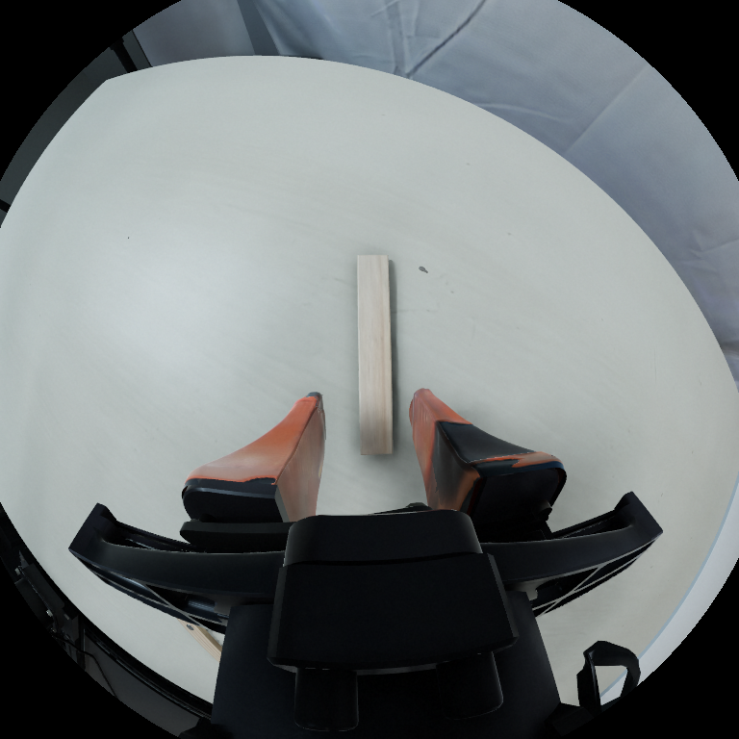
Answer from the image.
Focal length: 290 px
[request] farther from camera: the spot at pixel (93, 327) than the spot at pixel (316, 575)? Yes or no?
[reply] Yes.
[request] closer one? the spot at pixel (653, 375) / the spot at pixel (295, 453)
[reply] The spot at pixel (295, 453).
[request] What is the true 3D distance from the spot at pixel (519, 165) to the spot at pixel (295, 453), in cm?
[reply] About 24.5 centimeters.
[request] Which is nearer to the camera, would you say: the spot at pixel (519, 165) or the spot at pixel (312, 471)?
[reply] The spot at pixel (312, 471).
